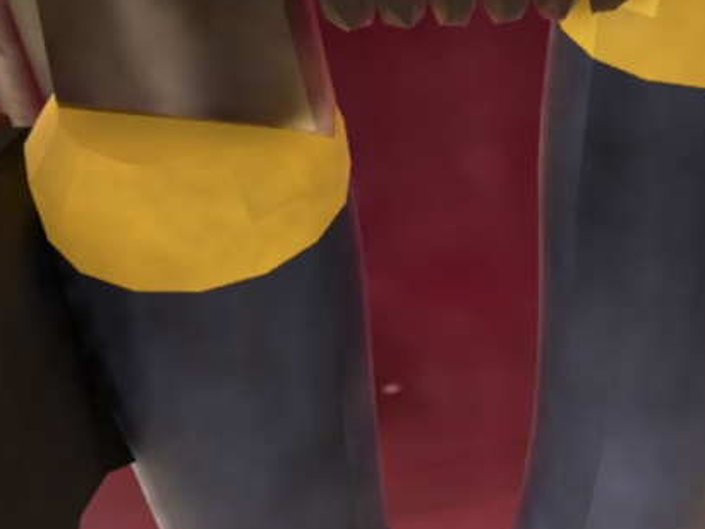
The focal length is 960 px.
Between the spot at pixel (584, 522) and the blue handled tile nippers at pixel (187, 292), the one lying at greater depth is the spot at pixel (584, 522).
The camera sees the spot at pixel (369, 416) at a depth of 0.076 metres.
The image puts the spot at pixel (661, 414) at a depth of 0.065 metres.
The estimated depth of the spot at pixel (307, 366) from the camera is 0.064 metres.
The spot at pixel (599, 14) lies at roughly 0.048 metres from the camera.
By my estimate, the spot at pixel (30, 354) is 0.061 metres from the camera.
